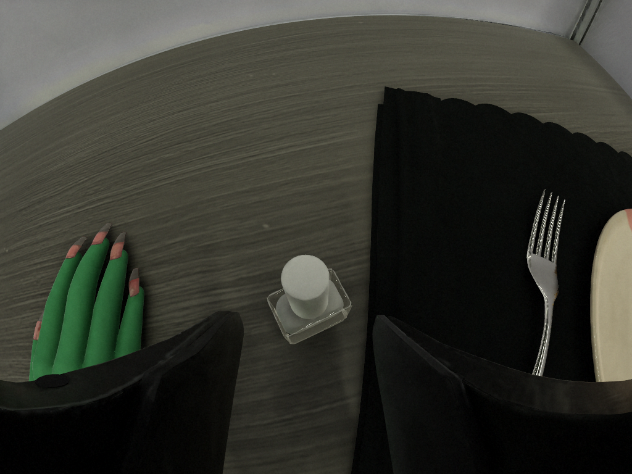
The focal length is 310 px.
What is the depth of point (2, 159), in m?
0.231
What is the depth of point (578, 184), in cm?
18.9
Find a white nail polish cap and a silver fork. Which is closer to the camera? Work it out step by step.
White nail polish cap: pixel (313, 284), depth ~ 9.8 cm
Silver fork: pixel (540, 274), depth ~ 15.1 cm
Comparison: 9.8 < 15.1
Closer: white nail polish cap
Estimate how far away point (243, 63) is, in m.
0.260
